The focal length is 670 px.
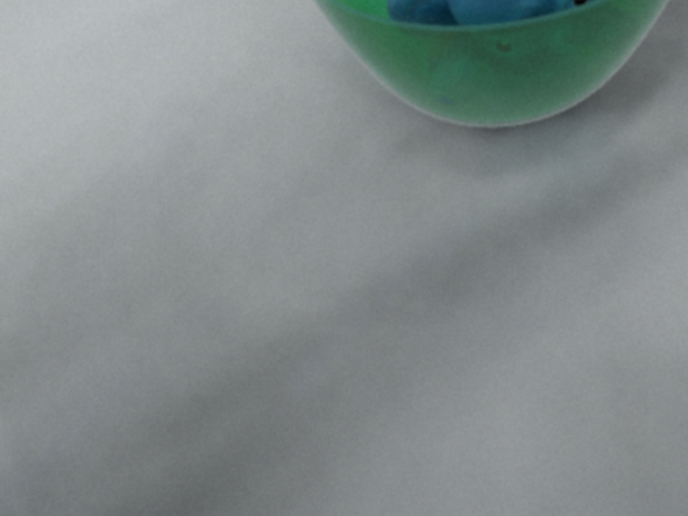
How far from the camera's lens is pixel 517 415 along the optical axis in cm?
21.3

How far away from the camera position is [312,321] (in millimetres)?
248

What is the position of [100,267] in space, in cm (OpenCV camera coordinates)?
(-10.0, 0.3, 28.5)

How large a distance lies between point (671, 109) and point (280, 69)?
0.586 feet

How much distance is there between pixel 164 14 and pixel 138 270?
167mm

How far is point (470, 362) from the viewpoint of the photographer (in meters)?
0.226

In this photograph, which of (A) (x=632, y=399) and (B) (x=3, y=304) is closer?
(A) (x=632, y=399)

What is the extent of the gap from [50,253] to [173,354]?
0.274 feet

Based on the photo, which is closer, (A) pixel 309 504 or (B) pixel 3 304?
(A) pixel 309 504

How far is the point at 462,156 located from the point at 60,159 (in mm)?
192

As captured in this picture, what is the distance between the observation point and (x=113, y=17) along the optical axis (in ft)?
1.239

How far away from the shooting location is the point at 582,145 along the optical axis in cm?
25.8

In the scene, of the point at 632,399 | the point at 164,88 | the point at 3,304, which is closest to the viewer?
the point at 632,399

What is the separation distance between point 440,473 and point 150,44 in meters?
0.267

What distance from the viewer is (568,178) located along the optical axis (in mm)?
252

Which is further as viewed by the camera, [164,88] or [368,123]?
[164,88]

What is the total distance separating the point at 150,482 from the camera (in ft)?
0.764

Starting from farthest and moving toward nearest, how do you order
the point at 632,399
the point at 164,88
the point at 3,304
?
1. the point at 164,88
2. the point at 3,304
3. the point at 632,399

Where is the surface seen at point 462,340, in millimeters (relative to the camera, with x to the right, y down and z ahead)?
(41, 28, 230)

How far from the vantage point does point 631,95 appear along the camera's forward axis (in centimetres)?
26.4

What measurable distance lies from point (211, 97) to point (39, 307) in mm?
121

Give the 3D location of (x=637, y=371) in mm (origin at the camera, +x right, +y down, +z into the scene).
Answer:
(93, 36, 210)

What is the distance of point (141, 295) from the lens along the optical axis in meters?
0.273
